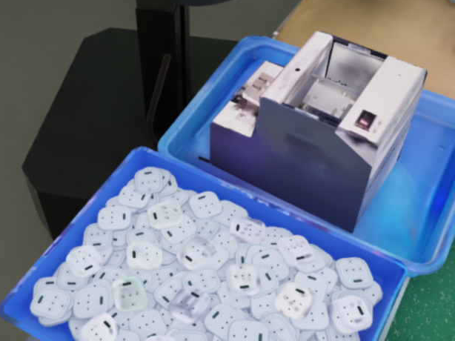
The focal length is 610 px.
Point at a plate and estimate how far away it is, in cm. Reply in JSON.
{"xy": [55, 299], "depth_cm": 58.7}
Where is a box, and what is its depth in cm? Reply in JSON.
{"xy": [285, 156], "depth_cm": 62.8}
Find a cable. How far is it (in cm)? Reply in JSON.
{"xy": [150, 134], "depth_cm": 75.3}
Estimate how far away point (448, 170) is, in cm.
69.9
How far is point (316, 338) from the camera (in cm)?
54.5
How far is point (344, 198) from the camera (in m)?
0.617
